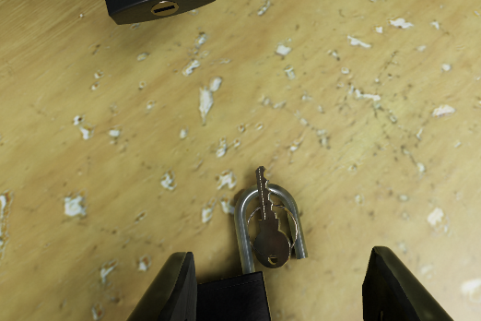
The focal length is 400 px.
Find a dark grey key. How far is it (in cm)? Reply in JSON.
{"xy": [269, 245], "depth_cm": 16.3}
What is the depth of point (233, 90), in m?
0.193
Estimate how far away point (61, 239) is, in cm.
17.0
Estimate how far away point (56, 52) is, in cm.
20.2
